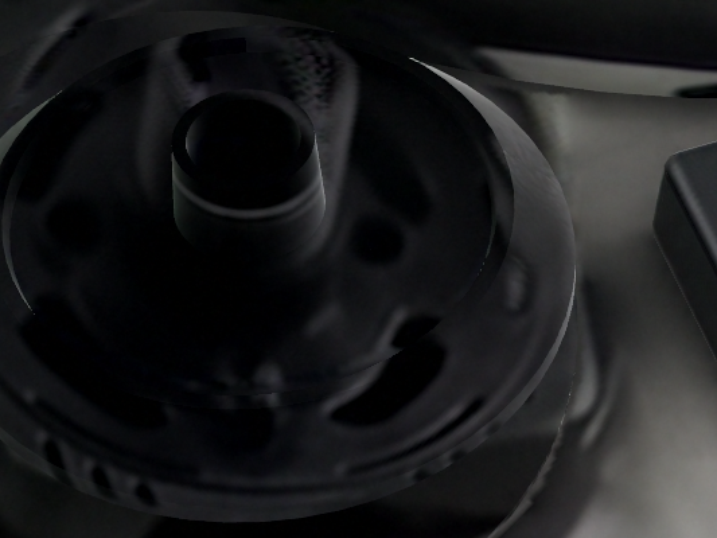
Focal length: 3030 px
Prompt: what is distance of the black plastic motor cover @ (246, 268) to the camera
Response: 52.9 cm

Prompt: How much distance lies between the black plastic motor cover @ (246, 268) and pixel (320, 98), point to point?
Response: 4.6 cm

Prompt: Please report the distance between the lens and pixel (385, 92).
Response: 56.1 cm

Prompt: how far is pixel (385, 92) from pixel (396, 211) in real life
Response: 3.1 cm

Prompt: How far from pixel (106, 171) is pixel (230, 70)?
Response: 3.4 cm

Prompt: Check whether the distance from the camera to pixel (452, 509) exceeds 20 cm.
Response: yes

